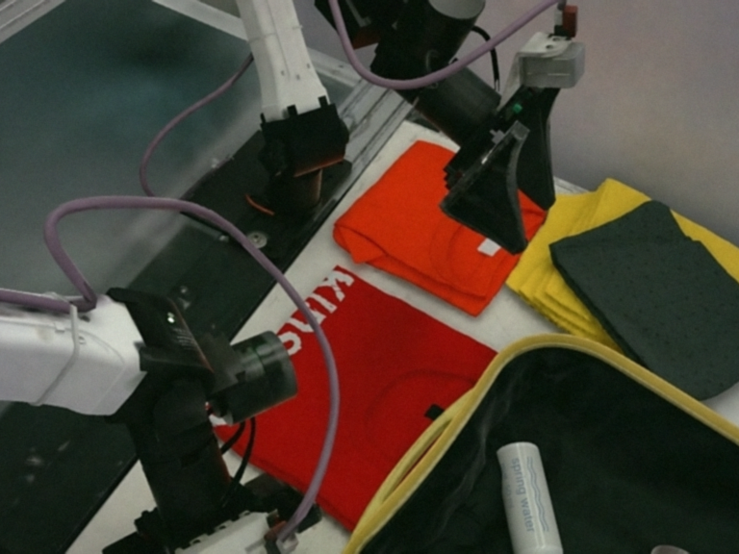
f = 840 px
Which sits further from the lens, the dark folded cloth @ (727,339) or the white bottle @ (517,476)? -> The dark folded cloth
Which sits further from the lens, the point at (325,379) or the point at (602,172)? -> The point at (602,172)
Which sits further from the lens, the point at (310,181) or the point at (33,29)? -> The point at (33,29)
